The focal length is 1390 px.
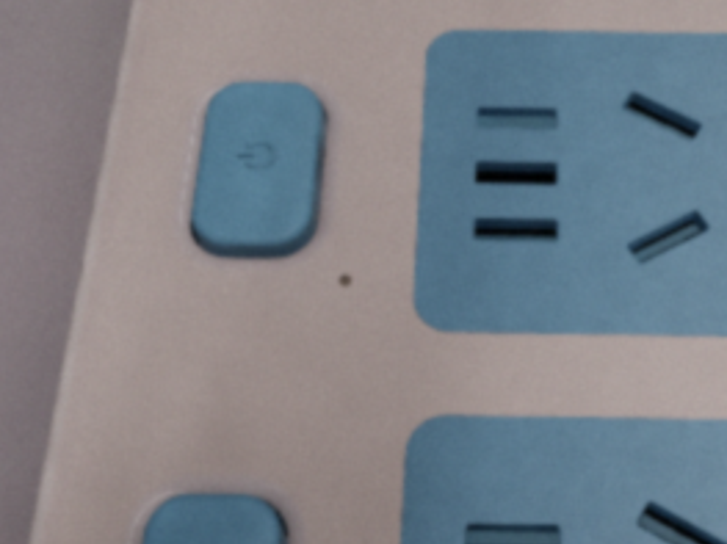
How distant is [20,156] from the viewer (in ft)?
0.564

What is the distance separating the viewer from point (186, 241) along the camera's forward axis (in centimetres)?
13.1

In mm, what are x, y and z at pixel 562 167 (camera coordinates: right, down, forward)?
(19, -10, 131)

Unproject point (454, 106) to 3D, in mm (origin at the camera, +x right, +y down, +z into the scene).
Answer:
(9, -16, 135)

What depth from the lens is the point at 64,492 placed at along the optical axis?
120 millimetres

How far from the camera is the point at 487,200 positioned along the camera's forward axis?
0.130 metres

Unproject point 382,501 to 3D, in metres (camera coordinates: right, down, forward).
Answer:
(0.002, 0.019, 0.117)

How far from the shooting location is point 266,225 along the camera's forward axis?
12.9 centimetres

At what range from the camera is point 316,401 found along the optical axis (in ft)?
0.400

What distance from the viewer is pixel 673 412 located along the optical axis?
11.9 cm

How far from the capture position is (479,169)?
13.3cm

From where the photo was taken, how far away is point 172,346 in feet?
0.412
